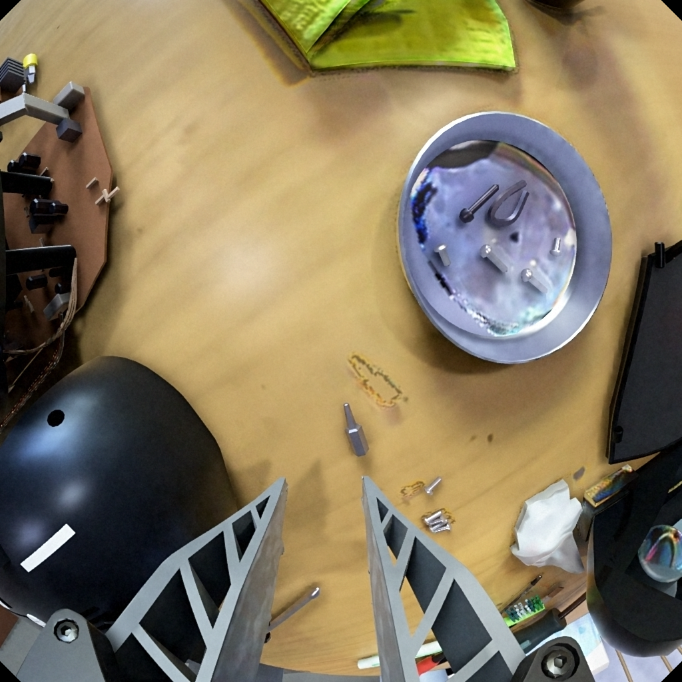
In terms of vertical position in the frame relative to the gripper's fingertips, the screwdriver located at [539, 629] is further down.
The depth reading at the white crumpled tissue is 0.14 m.
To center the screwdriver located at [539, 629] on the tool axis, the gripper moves 0.20 m to the right and 0.26 m down.
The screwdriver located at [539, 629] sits 0.18 m from the camera.
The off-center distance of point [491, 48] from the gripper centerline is 0.06 m to the right.
